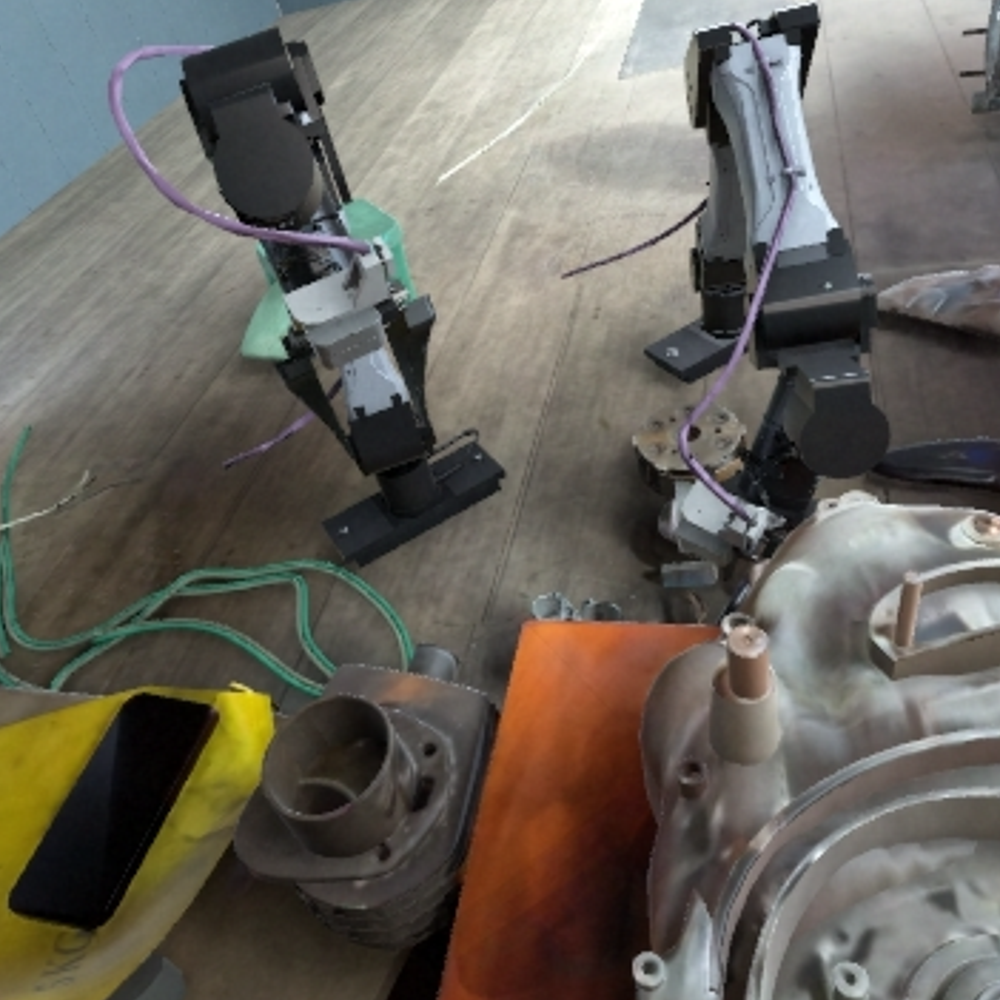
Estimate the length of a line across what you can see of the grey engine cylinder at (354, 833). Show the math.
Real span ~ 15.1 cm
Endpoints: (330, 931), (396, 669)
Apparent span = sqrt((396 - 330)**2 + (931 - 669)**2) = 270 px
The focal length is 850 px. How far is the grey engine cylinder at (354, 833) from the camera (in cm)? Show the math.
Distance from the camera = focal length * real span / apparent span = 850 * 15.1 / 270 = 47.5 cm
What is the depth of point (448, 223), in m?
1.569
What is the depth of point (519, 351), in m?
1.191
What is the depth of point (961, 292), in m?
0.961
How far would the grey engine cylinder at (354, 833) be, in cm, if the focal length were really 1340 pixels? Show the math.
Distance from the camera = focal length * real span / apparent span = 1340 * 15.1 / 270 = 74.9 cm
